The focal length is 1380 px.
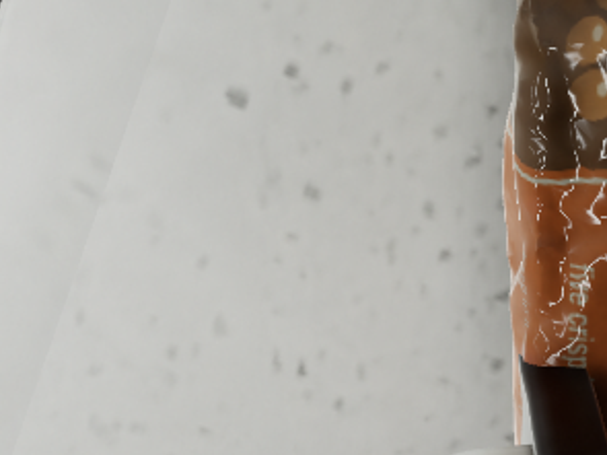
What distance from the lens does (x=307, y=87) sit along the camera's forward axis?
17.7 centimetres

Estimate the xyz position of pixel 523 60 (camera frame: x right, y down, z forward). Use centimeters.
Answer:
(2.4, -1.8, 14.7)

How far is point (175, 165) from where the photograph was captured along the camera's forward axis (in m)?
0.182

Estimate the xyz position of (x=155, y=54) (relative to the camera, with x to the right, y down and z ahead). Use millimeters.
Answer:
(-19, -22, 178)

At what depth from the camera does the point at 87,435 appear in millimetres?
196

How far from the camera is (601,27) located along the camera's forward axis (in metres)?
0.142

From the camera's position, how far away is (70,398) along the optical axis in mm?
194

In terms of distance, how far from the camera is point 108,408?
0.638ft

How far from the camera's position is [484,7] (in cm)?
17.2

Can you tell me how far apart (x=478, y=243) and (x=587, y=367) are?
0.034 metres

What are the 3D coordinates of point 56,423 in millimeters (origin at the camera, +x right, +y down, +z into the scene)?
(-34, 27, 196)

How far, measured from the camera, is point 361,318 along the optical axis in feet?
0.613

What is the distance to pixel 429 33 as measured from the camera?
17.4cm

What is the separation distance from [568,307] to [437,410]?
4.4 cm
